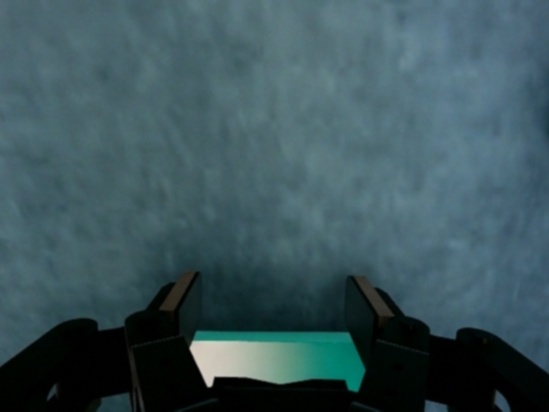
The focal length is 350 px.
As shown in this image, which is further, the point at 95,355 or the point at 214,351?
the point at 214,351

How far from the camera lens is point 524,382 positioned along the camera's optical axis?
81mm

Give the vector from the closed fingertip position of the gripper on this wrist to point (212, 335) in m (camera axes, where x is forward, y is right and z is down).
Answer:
(0.000, -0.026, 0.017)

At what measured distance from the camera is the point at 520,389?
0.258 feet

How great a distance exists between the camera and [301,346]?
13.8cm

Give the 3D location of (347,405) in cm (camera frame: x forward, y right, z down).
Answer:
(7.3, 1.5, 4.2)

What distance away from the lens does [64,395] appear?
0.093 m

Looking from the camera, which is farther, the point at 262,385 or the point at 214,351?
the point at 214,351

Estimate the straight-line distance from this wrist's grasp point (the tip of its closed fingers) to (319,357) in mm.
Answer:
30

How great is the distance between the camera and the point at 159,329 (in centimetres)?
9.7

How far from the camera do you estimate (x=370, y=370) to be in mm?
75

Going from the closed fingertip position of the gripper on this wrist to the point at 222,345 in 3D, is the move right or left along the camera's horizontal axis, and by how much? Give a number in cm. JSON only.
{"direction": "left", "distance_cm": 2.0}

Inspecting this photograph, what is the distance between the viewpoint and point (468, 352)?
0.312 feet

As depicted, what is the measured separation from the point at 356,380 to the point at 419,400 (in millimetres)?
71

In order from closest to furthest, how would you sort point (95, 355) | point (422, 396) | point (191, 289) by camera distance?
point (422, 396)
point (95, 355)
point (191, 289)

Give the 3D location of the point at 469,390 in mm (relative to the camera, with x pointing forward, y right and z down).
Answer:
(97, 53, 51)

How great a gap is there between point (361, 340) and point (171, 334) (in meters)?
0.068

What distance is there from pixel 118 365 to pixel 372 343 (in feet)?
0.253

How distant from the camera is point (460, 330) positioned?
0.103 metres

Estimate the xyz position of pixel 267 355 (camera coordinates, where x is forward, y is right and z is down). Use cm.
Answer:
(13.5, -0.3, 5.8)

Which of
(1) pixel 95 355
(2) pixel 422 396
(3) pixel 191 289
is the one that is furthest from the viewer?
(3) pixel 191 289

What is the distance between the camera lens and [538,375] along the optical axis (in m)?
0.084

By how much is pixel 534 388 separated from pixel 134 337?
9.7 centimetres

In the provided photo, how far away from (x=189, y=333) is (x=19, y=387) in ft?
0.191
